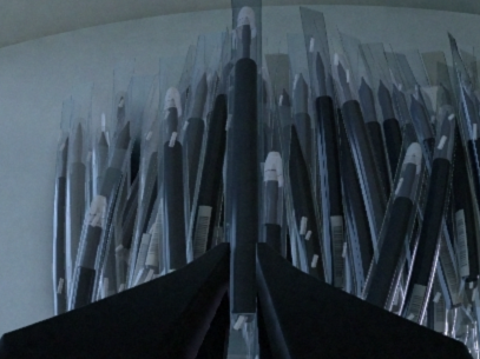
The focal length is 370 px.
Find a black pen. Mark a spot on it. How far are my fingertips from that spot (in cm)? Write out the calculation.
Where the fingertips would meet: pixel (243, 261), depth ~ 10.6 cm
Black pen: pixel (249, 166), depth ~ 11.4 cm
Ahead = object depth - fingertip depth = 11.4 - 10.6 = 0.8 cm
Right of the fingertips ~ 0.2 cm
Down from the fingertips ~ -2.8 cm
Straight-line distance = sqrt(ahead**2 + right**2 + down**2) = sqrt(0.8**2 + 0.2**2 + (-2.8)**2) = 2.9 cm
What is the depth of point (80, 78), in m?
0.226
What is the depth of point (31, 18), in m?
0.234
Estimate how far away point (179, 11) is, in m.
0.257
